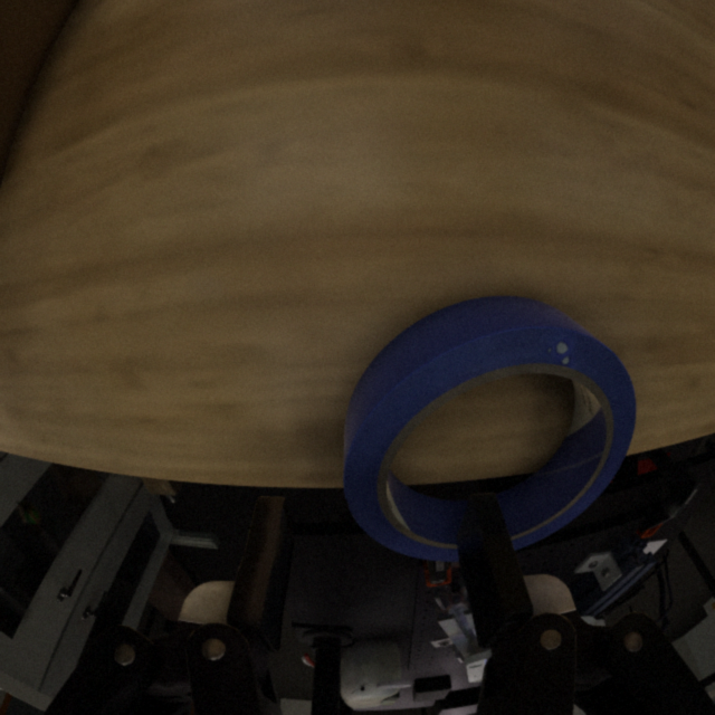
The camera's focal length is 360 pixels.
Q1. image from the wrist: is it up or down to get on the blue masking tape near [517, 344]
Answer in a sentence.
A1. Seen from the hand camera, aiming at the blue masking tape near [517, 344] calls for a shift up.

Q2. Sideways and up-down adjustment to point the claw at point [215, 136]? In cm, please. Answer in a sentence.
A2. To point right at point [215, 136], I need to shift 4.5 centimeters left and 9.9 centimeters up.

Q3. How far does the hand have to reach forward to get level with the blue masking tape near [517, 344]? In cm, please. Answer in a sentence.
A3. Moving straight along its axis, the tool tip reaches the level of the blue masking tape near [517, 344] after 1.0 centimeters.

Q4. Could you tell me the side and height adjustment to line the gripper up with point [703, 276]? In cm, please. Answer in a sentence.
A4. To point right at point [703, 276], I need to shift 13.5 centimeters right and 6.8 centimeters up.

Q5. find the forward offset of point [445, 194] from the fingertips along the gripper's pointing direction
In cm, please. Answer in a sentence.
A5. The remaining forward travel before the fingers are even with point [445, 194] is 3.5 centimeters.

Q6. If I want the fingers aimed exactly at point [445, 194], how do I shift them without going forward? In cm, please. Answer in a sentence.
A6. Relative to where the gripper currently aims, point [445, 194] lies 1.9 centimeters right and 8.1 centimeters up.

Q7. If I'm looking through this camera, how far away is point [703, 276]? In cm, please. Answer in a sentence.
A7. Point [703, 276] has a depth from the camera of 9.4 centimeters.

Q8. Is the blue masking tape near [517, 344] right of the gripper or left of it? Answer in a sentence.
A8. With the gripper as reference, the blue masking tape near [517, 344] sits to the right.

